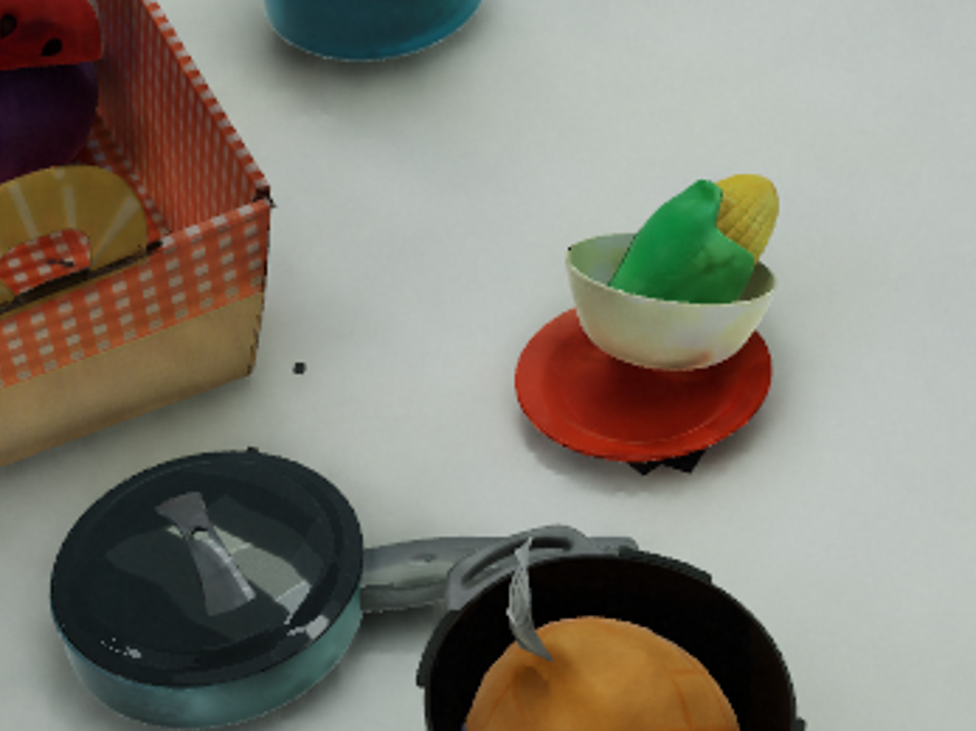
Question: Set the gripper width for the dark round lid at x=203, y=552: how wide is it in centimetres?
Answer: Something like 11 centimeters.

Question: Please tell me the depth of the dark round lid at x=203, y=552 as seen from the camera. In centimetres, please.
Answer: Somewhere near 88 centimeters.

